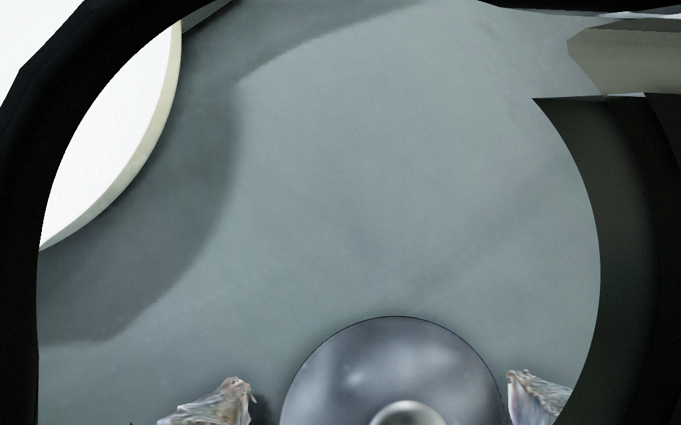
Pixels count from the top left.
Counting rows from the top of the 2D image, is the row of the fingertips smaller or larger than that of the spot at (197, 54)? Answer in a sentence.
The row number is larger for the fingertips.
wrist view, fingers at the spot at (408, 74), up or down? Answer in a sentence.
In the gripper's camera frame, the direction toward the spot at (408, 74) is up.
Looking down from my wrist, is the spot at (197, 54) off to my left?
yes
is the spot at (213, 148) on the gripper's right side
no
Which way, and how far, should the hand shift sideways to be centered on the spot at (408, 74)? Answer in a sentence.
The horizontal offset in the image from the tool tip to the spot at (408, 74) is 0.8 cm right.
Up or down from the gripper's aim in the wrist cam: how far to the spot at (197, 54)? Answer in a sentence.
Seen from the wrist camera, the spot at (197, 54) sits off the gripper axis vertically, at 7.6 cm up.
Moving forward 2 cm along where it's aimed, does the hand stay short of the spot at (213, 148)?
yes
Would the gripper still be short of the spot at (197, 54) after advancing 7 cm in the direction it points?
no
